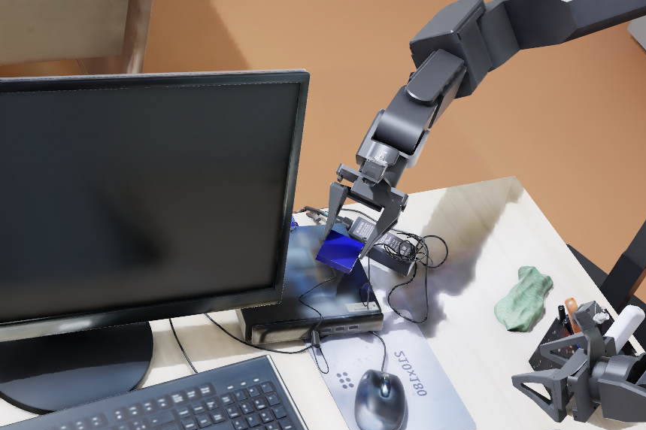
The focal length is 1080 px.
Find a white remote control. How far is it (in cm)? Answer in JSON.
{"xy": [626, 319], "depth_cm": 146.9}
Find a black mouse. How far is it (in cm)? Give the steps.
Position in the image: (376, 416)
Edges: (354, 401), (405, 401)
Size in the image = 405 - 354 = 51 px
True size ≈ 6.8 cm
Distance = focal length · true size / size in the image = 1080 · 6.8 / 51 = 144.0 cm
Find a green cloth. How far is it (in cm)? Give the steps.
Position in the image: (528, 304)
Edges: (509, 290), (542, 312)
Size in the image = √((542 - 509)² + (312 - 290)²) = 40 px
True size ≈ 6.0 cm
Distance = focal length · true size / size in the image = 1080 · 6.0 / 40 = 162.0 cm
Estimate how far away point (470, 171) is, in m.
3.02
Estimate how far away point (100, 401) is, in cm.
129.3
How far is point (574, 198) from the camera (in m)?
3.07
